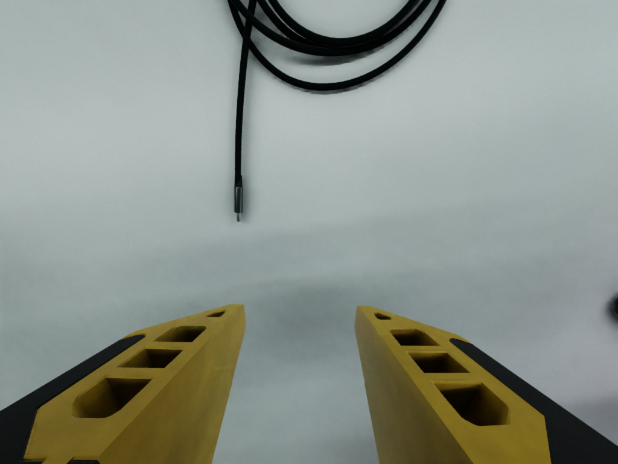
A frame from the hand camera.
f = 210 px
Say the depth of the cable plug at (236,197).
Approx. 152 mm
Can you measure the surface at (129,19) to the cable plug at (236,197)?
Approx. 130 mm
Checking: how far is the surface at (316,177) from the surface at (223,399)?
Approx. 138 mm
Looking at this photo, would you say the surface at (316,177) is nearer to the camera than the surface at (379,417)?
Nope
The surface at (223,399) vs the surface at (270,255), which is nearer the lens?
The surface at (223,399)
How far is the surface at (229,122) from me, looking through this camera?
Approx. 151 mm
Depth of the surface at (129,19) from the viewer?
Approx. 135 mm
